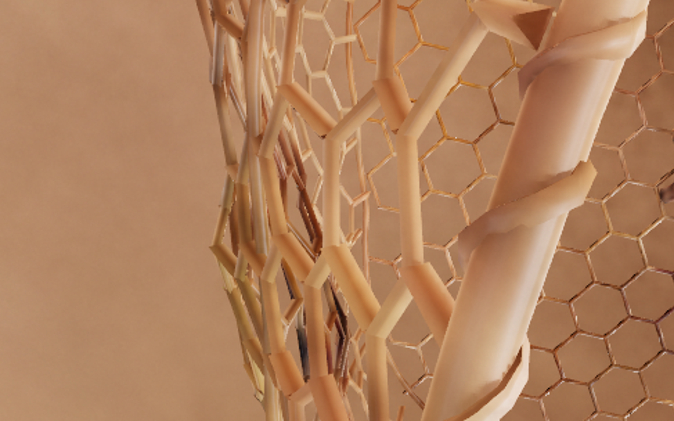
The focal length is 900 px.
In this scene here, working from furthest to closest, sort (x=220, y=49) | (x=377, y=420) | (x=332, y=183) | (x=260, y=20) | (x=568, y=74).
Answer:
1. (x=220, y=49)
2. (x=260, y=20)
3. (x=332, y=183)
4. (x=377, y=420)
5. (x=568, y=74)

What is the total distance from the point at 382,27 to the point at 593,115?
2.29 inches

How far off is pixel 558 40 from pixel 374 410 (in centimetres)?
5.5

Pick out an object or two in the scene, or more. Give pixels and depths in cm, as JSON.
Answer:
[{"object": "tan mesh basket", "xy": [498, 360], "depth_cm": 7.6}]

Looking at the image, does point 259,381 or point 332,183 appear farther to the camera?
point 259,381

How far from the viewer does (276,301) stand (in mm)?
159

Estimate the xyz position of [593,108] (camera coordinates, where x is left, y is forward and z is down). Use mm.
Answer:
(-21, 73, -8)

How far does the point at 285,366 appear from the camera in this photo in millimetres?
149

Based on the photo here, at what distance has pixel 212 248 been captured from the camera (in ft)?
0.663

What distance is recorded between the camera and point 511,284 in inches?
2.95

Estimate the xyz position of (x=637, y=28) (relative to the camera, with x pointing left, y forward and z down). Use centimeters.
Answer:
(-2.4, 7.4, -1.5)

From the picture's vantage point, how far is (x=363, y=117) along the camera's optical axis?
0.128m

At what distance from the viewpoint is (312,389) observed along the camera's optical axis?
127 mm

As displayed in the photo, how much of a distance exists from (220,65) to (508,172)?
0.136 metres

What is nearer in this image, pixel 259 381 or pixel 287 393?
pixel 287 393

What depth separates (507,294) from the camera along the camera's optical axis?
75 millimetres

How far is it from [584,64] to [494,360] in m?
0.025

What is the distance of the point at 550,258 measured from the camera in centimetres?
7.6
